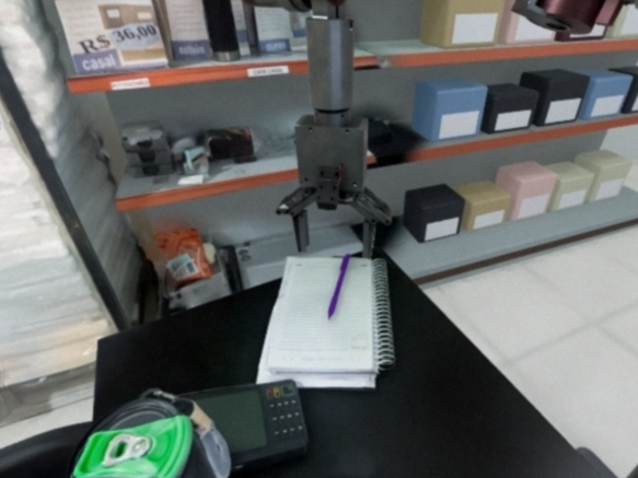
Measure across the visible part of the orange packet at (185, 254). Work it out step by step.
True size: about 13.9 cm
Edge pixels: (167, 260), (204, 249)
Apparent size = sqrt((204 - 167)^2 + (260 - 249)^2) = 39 px
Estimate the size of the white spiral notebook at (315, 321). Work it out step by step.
True size: about 17.0 cm
Edge pixels: (270, 319), (391, 325)
Apparent size = sqrt((391 - 270)^2 + (325 - 319)^2) = 121 px
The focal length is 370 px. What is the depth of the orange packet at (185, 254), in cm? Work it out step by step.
Distance from the camera = focal length * true size / apparent size = 370 * 13.9 / 39 = 131.9 cm
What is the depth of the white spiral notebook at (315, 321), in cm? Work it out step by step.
Distance from the camera = focal length * true size / apparent size = 370 * 17.0 / 121 = 52.0 cm
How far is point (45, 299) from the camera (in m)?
1.018
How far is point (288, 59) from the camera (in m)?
1.109
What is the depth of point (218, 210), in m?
1.577
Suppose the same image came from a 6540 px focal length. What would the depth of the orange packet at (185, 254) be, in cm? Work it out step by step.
Distance from the camera = focal length * true size / apparent size = 6540 * 13.9 / 39 = 2330.9 cm
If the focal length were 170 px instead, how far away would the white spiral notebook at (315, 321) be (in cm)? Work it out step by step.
Distance from the camera = focal length * true size / apparent size = 170 * 17.0 / 121 = 23.9 cm
